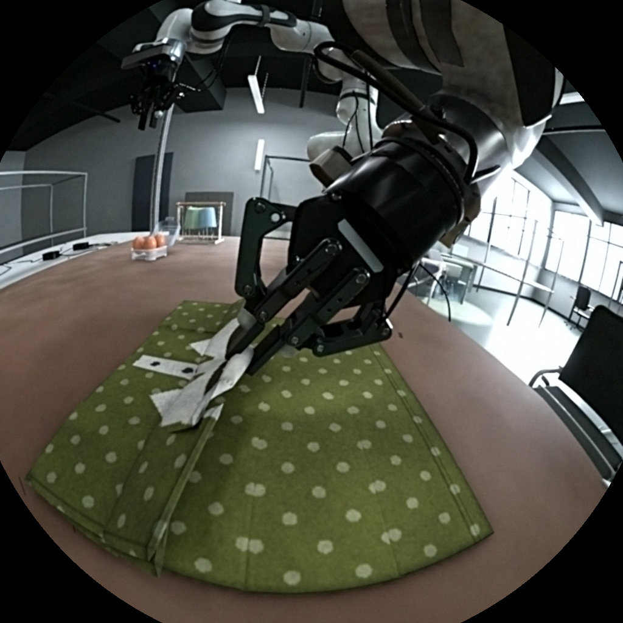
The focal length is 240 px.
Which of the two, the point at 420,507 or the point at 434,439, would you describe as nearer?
the point at 420,507

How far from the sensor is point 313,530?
8.9cm

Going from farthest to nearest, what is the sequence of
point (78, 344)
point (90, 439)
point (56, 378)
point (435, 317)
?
point (435, 317) > point (78, 344) > point (56, 378) > point (90, 439)

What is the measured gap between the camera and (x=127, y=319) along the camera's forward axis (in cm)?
27.0

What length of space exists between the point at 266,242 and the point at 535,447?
1189 mm

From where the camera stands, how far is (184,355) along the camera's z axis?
0.694 feet

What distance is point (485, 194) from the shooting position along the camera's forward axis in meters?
0.103

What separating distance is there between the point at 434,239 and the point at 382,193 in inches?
1.64

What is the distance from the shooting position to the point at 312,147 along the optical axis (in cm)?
55.4

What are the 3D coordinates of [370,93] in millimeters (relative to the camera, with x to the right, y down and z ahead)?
(166, -610, 455)

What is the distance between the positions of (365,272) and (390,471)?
13.2cm

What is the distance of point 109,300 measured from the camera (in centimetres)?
31.1

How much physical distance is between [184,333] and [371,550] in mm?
265

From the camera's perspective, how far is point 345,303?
144 mm

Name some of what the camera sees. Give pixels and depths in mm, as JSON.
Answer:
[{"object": "cup rack", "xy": [191, 204], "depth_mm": 918}, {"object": "egg carton", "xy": [167, 226], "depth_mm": 716}]

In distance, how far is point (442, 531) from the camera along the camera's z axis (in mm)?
82

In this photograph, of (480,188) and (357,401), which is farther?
(357,401)

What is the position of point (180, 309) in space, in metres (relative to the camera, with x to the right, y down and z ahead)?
(-0.181, -0.003, 0.295)
